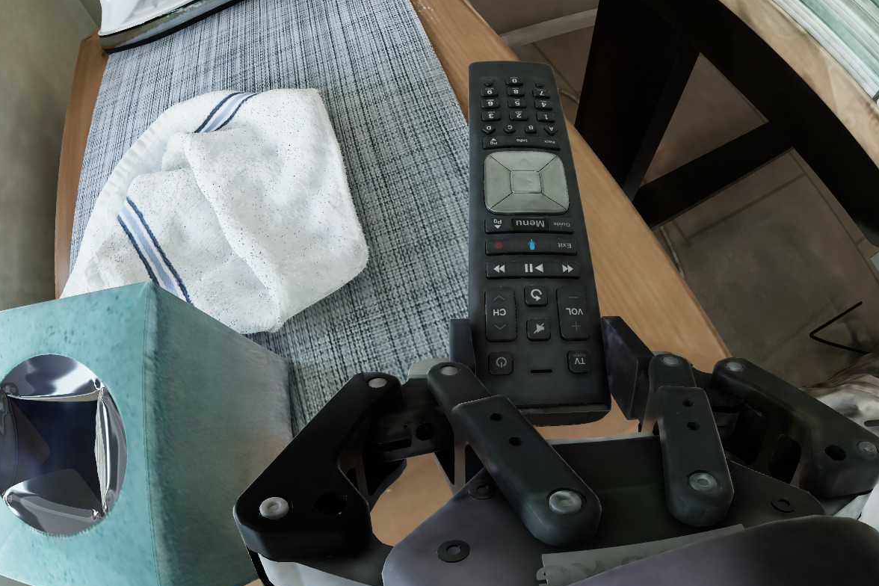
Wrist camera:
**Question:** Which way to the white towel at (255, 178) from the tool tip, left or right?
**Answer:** left

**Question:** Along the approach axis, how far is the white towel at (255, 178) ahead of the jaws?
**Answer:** approx. 12.4 cm

